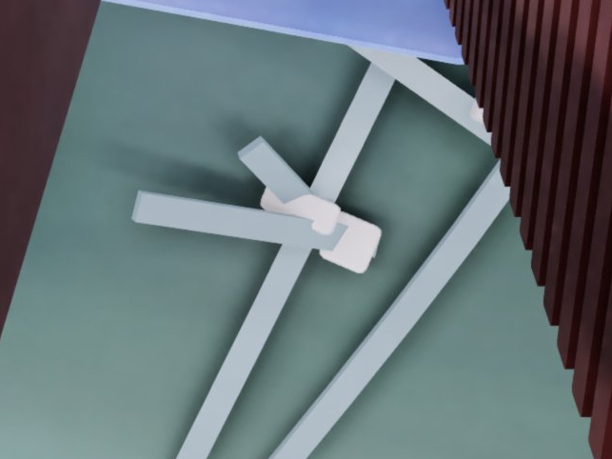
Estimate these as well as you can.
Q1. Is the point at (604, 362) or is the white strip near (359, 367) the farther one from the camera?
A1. The white strip near (359, 367).

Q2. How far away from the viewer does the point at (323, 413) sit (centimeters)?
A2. 24.1 centimeters.

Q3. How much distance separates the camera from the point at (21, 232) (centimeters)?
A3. 8.1 centimeters.

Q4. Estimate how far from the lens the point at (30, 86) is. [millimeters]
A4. 84 millimeters.

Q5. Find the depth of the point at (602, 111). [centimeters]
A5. 6.7 centimeters.

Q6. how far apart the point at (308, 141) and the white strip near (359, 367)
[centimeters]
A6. 4.0 centimeters.

